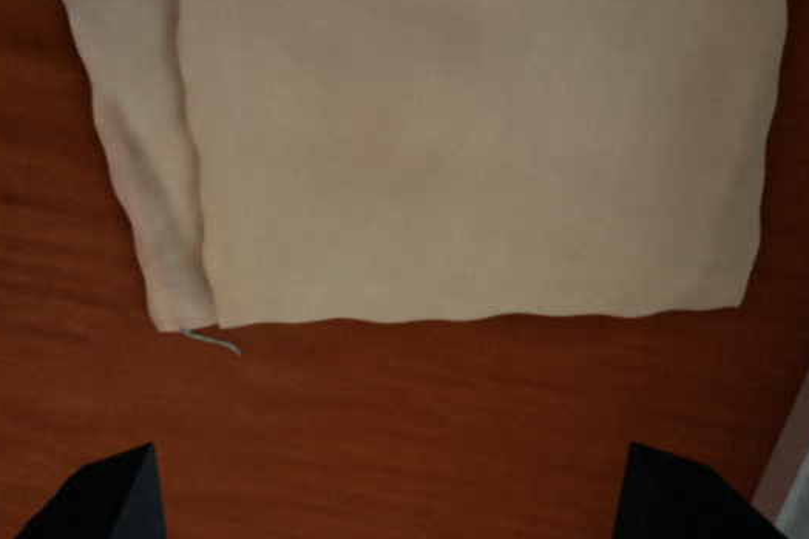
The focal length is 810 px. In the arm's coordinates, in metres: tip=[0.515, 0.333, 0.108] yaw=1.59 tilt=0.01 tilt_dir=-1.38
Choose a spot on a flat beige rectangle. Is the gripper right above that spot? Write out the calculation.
Flat beige rectangle: pixel (504, 139)
Spot straight below the gripper: (378, 301)
Gap right in the image ≈ 0.023 m
Gap up in the image ≈ 0.033 m
Image right, in the arm's axes = (cos(yaw), sin(yaw)) = (cos(1.59), sin(1.59)) = (-0.019, 1.000)
Image up, in the arm's axes = (-sin(yaw), cos(yaw)) = (-1.000, -0.019)
Move = gap right × image right + gap up × image up = 0.023 × (-0.019, 1.000) + 0.033 × (-1.000, -0.019) = (-0.033, 0.022) m
Target = tip + move = (0.515, 0.333) + (-0.033, 0.022) = (0.482, 0.355) m
Length of the move = √((-0.033)² + 0.022²) = 0.040 m
Lined up (within 0.02 m)? 0.040 ≥ 0.02, so no
